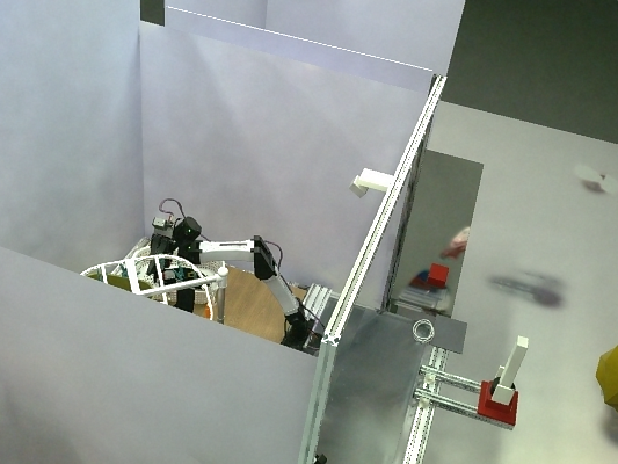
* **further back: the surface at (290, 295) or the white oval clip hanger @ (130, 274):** the surface at (290, 295)
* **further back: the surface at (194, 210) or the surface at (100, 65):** the surface at (194, 210)
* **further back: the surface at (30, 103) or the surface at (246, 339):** the surface at (30, 103)
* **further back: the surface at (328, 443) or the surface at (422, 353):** the surface at (422, 353)
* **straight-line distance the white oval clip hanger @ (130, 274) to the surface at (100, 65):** 0.72 m
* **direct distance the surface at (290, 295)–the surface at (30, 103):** 1.05 m
